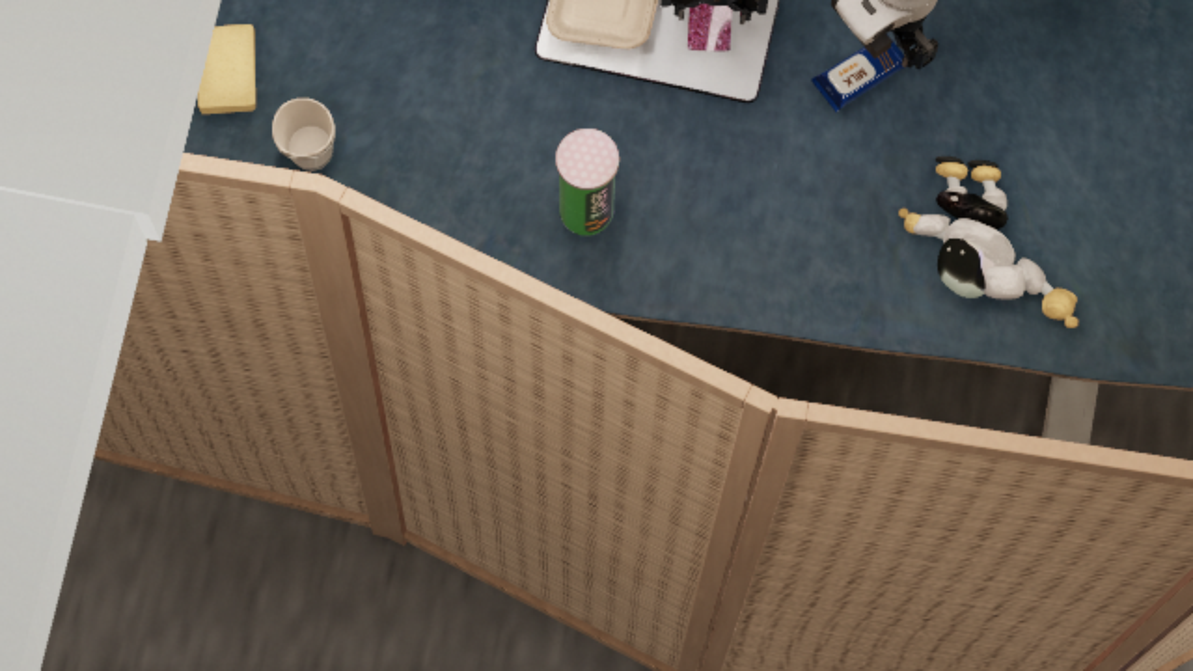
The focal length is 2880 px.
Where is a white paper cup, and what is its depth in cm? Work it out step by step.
Position in the image: (297, 136)
Edges: (272, 128), (333, 128)
Size in pixels = 333 - 272 = 61 px
True size ~ 8.3 cm
Distance = focal length * true size / size in pixels = 2880 * 8.3 / 61 = 391.9 cm
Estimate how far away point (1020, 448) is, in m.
2.653
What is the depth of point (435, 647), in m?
4.334
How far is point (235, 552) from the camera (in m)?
4.372
